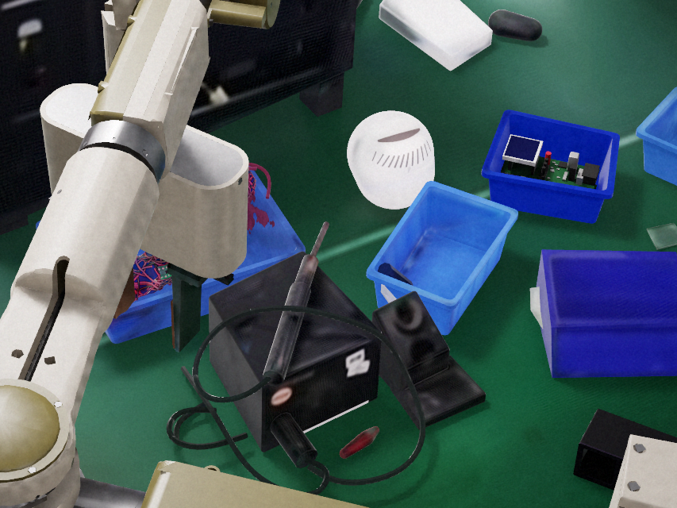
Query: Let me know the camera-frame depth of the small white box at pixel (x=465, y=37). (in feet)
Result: 6.5ft
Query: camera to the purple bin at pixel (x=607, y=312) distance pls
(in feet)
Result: 5.3ft
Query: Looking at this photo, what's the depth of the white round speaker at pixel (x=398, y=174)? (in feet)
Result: 5.8ft
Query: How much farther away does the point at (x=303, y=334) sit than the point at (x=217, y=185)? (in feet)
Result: 1.1ft
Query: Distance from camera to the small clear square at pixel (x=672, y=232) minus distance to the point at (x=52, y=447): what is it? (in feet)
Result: 3.0ft
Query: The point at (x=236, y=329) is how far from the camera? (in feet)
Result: 5.1ft
